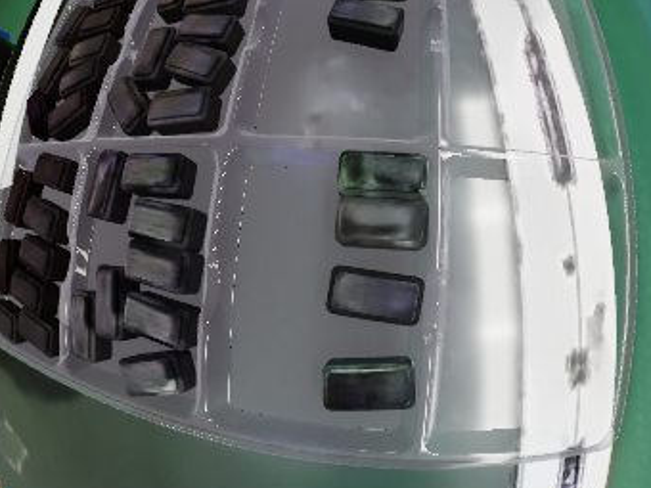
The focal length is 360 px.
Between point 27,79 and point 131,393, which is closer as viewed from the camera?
point 131,393

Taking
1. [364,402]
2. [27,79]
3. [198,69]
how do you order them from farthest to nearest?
[27,79] > [198,69] > [364,402]

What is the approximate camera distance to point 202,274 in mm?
121

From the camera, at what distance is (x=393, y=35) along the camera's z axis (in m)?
0.109

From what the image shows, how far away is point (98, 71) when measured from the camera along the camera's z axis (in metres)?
0.130

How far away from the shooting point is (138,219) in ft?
0.371

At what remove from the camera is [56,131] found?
12.9 centimetres

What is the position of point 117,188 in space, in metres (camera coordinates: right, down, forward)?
(-0.079, -0.019, 0.120)

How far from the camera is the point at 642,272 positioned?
10.2 centimetres

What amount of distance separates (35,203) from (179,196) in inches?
3.11

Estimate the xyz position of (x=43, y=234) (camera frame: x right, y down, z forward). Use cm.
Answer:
(-12.1, -0.1, 12.1)

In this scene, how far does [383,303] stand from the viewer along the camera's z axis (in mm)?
98

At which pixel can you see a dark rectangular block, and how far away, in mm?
(138, 307), 110 mm

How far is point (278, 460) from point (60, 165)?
14.7 centimetres

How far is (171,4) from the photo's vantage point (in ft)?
0.413

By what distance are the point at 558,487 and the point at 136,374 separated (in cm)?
16.2

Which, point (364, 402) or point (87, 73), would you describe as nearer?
point (364, 402)

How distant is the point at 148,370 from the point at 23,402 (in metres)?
0.121

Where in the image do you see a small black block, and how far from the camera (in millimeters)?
(385, 18), 107 millimeters
